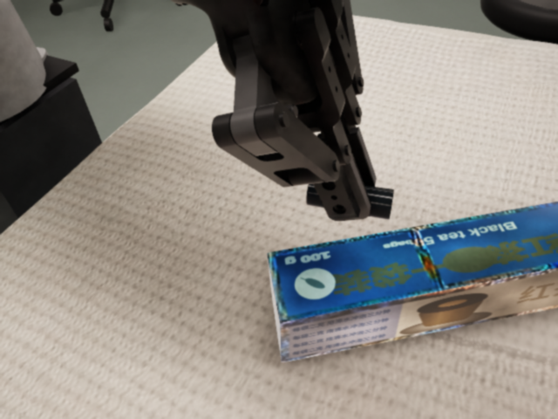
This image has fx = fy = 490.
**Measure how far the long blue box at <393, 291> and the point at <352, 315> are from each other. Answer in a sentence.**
The Euclidean distance from the long blue box at <393, 291> to the point at <352, 315> measures 2.7 centimetres.

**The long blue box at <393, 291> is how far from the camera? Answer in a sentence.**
The estimated depth of the long blue box at <393, 291> from the camera is 27.7 centimetres.

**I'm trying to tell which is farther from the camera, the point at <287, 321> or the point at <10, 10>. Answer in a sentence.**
Of the point at <287, 321> and the point at <10, 10>, the more remote from the camera is the point at <10, 10>.

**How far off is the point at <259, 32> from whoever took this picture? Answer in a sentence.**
Measured from the camera, the point at <259, 32> is 16.3 centimetres away.

